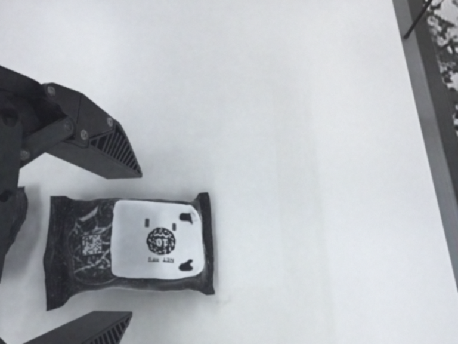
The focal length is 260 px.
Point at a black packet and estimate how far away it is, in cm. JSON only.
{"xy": [154, 255], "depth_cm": 19.6}
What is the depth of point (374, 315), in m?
0.264
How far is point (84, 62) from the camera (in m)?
0.260
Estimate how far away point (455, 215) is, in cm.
129.4
